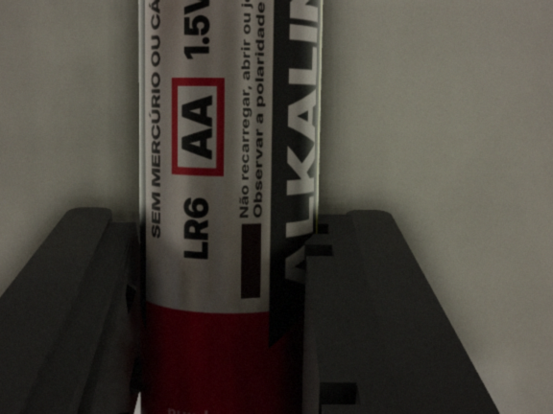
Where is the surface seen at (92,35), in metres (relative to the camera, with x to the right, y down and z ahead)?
(-0.018, -0.017, 0.080)

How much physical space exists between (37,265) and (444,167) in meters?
0.04

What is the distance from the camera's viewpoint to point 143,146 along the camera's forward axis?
61 mm

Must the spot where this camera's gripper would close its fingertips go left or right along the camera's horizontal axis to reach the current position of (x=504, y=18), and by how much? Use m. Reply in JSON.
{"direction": "right", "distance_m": 0.027}

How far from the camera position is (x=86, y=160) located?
8.1 centimetres

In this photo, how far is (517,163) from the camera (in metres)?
0.09

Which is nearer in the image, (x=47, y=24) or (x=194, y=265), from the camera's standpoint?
(x=194, y=265)

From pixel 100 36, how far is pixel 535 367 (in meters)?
0.06

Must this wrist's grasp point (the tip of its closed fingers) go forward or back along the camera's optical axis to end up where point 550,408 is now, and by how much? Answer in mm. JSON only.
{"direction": "forward", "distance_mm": 18}

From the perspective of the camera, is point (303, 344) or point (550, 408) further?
point (550, 408)

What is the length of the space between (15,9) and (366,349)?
5.1 centimetres

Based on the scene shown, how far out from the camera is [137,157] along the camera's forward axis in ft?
0.27

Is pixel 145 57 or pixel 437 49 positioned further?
pixel 437 49

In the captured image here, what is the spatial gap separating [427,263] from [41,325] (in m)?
0.05

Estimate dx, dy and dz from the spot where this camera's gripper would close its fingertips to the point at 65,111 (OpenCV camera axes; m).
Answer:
(-0.017, -0.017, 0.010)

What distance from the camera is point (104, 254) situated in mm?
61

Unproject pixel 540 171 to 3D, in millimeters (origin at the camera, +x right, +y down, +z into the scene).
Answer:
(27, -4, 85)

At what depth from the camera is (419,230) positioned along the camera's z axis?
0.278 ft

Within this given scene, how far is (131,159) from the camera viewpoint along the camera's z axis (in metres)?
0.08

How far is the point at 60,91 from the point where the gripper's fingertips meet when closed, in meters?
0.03

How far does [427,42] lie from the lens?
83 mm

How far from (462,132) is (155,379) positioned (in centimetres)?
4.1

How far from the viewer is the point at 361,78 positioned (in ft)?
0.27

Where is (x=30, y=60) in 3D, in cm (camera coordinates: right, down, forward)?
(-2.4, -1.4, 7.9)
